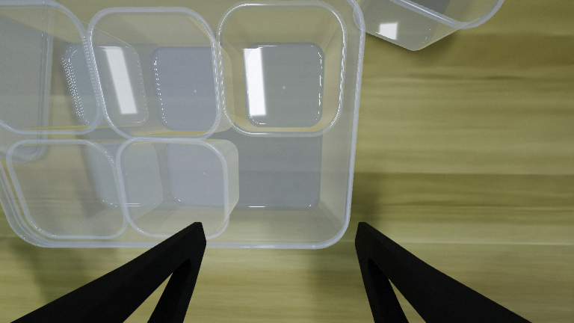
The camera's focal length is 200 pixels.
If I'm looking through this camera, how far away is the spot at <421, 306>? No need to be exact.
approx. 5 cm
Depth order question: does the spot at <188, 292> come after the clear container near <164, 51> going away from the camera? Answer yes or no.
no
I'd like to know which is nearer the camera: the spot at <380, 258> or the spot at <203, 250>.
the spot at <380, 258>
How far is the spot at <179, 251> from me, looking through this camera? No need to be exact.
approx. 7 cm
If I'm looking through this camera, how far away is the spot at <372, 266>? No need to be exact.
approx. 8 cm
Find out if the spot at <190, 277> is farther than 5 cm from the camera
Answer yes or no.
yes
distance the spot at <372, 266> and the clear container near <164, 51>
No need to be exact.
approx. 24 cm
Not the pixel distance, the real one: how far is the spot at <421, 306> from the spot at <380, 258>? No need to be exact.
approx. 2 cm
